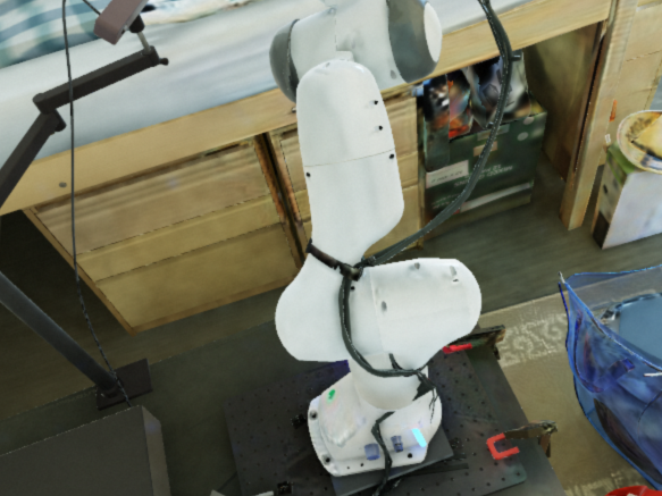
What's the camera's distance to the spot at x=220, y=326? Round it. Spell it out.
Two hundred sixteen centimetres
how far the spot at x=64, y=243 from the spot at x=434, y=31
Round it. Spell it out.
One hundred thirty-five centimetres
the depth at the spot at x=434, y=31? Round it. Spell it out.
Seventy-three centimetres
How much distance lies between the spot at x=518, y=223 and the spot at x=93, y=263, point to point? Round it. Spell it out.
One hundred forty centimetres
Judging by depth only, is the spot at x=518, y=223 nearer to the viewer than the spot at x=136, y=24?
No
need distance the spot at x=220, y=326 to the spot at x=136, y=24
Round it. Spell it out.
One hundred thirty-six centimetres
